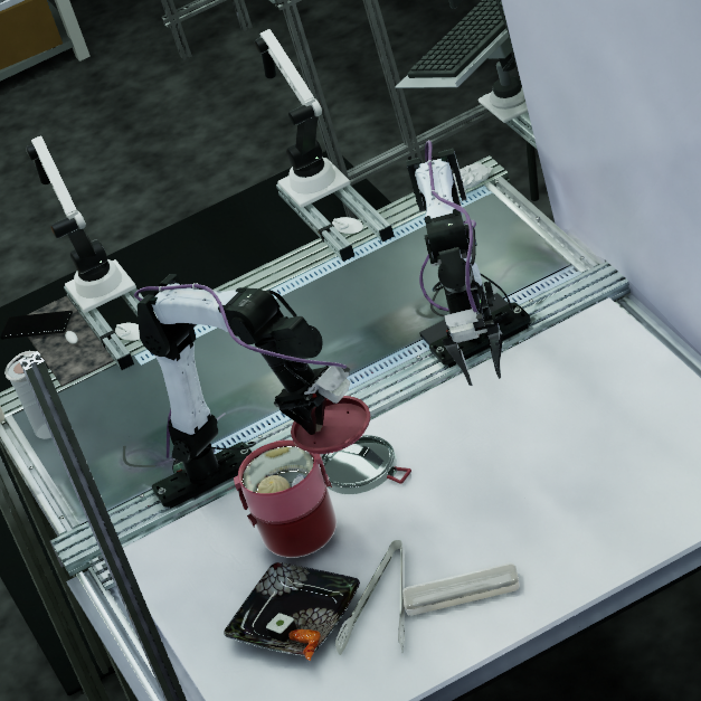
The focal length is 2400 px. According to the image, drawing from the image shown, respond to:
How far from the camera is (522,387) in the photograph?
4588 mm

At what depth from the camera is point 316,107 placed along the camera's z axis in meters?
5.033

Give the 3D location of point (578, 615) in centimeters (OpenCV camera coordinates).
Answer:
(39.1, 45.5, 411.0)

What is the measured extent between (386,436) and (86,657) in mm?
883

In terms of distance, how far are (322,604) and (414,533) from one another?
0.224 m

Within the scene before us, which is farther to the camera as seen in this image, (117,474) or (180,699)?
(117,474)

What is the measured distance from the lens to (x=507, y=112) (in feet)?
16.639

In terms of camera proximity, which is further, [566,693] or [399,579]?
[566,693]

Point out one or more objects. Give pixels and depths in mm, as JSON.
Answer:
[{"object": "dark floral plate", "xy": [280, 584], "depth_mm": 4309}, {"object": "red lunch box container", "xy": [294, 542], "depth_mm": 4328}, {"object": "beige cutlery case", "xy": [455, 593], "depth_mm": 4158}]

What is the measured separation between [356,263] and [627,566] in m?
1.163

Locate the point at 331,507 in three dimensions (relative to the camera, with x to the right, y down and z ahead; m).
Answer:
(-0.035, 0.285, 4.362)

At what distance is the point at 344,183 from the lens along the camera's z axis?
5215mm

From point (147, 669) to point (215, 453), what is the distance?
0.542 metres

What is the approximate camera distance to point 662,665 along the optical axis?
4980mm

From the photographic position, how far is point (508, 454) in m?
4.446

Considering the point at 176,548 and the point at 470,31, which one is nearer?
the point at 176,548

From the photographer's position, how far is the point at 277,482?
14.172 ft

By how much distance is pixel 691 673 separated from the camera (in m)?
4.943
